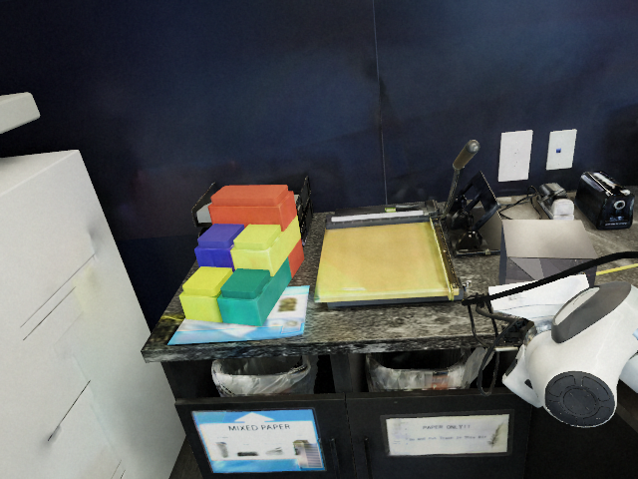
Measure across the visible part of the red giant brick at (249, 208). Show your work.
True span ≈ 21.7 cm
Edge pixels: (208, 208), (296, 208)
Span in the image = 296 − 208 = 88 px
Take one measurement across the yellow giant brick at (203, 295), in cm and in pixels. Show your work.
True span ≈ 12.5 cm
Edge pixels: (199, 320), (209, 267)
Span in the image = √((209 − 199)² + (320 − 267)²) = 54 px
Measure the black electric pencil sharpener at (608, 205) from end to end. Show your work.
True span ≈ 18.1 cm
Edge pixels: (579, 182), (632, 225)
Span in the image = √((632 − 579)² + (225 − 182)²) = 68 px
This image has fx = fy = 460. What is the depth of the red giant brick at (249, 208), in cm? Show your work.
Depth = focal length × true span / span in the image = 460 × 21.7 / 88 = 113.4 cm
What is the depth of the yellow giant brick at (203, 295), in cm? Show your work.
Depth = focal length × true span / span in the image = 460 × 12.5 / 54 = 106.5 cm
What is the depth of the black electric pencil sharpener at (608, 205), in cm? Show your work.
Depth = focal length × true span / span in the image = 460 × 18.1 / 68 = 122.4 cm
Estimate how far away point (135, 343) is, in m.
1.492
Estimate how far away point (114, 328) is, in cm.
138.4
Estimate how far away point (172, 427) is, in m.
1.702
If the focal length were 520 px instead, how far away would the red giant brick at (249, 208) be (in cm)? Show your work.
Depth = focal length × true span / span in the image = 520 × 21.7 / 88 = 128.2 cm
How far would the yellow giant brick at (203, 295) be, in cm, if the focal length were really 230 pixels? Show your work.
Depth = focal length × true span / span in the image = 230 × 12.5 / 54 = 53.2 cm
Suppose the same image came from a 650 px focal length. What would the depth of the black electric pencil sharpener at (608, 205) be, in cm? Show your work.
Depth = focal length × true span / span in the image = 650 × 18.1 / 68 = 173.0 cm
